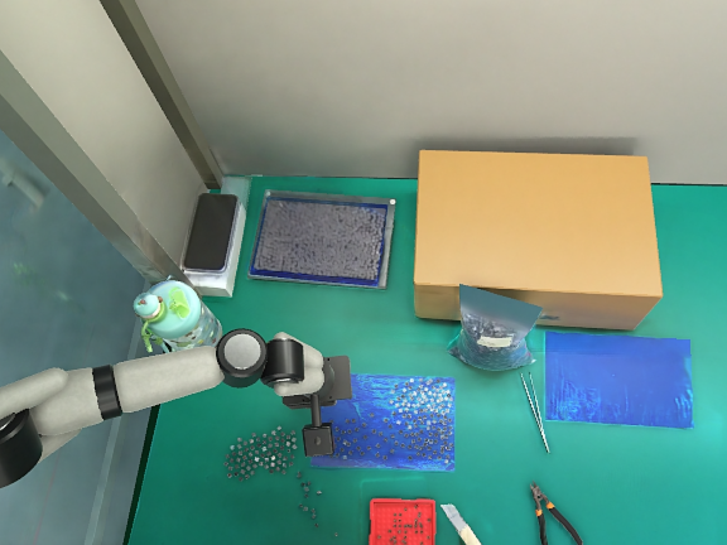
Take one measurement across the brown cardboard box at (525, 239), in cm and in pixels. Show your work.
True span ≈ 37.2 cm
Endpoints: (415, 236), (657, 243)
Span in pixels = √((657 − 415)² + (243 − 236)²) = 242 px
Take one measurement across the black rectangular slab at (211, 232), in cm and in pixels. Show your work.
True span ≈ 7.9 cm
Endpoints: (190, 228), (232, 237)
Span in pixels = √((232 − 190)² + (237 − 228)²) = 43 px
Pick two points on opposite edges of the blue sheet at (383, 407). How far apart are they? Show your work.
True span ≈ 15.0 cm
Endpoints: (382, 467), (385, 374)
Span in pixels = √((385 − 382)² + (467 − 374)²) = 93 px
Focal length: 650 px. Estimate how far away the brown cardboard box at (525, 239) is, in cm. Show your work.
Distance = focal length × true span / span in pixels = 650 × 37.2 / 242 = 99.9 cm
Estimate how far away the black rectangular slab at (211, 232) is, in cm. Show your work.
Distance = focal length × true span / span in pixels = 650 × 7.9 / 43 = 119.4 cm
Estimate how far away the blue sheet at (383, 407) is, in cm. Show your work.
Distance = focal length × true span / span in pixels = 650 × 15.0 / 93 = 104.8 cm
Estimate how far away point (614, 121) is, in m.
1.058
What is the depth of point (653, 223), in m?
1.011
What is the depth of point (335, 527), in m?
0.996
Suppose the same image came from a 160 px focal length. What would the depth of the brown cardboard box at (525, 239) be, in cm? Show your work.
Distance = focal length × true span / span in pixels = 160 × 37.2 / 242 = 24.6 cm
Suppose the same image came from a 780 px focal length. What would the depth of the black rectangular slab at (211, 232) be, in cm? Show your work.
Distance = focal length × true span / span in pixels = 780 × 7.9 / 43 = 143.3 cm
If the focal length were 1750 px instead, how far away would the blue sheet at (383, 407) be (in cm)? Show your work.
Distance = focal length × true span / span in pixels = 1750 × 15.0 / 93 = 282.3 cm
